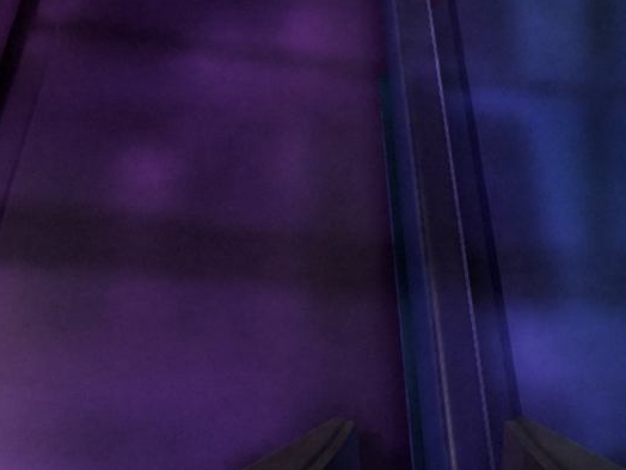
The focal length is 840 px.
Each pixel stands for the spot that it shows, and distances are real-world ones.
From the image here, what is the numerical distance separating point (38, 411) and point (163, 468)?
0.056 ft

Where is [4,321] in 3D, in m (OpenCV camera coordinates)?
(-0.040, 0.011, 0.116)

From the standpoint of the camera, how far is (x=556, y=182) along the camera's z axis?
13.4 centimetres

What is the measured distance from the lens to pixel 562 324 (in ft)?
0.400

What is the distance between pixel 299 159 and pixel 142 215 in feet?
0.083

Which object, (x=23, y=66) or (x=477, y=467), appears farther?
(x=23, y=66)

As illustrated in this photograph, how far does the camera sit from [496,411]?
0.116 m

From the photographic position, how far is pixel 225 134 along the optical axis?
133mm

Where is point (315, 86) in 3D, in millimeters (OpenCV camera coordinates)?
(1, -25, 139)

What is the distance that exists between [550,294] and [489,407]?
0.020 m

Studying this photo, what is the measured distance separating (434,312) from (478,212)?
2.6 cm

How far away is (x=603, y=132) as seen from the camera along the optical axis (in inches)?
5.52

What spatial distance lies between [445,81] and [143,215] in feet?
0.182

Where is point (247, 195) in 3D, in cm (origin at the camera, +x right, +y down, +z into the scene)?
(-1.0, -0.6, 12.9)

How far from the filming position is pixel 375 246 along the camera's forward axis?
12.9 centimetres

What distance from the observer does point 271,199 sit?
5.09 inches

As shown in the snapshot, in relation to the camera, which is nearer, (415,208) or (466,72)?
(415,208)

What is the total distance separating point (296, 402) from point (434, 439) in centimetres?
2.0

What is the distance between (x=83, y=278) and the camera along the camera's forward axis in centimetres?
12.0

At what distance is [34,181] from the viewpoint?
0.408 feet
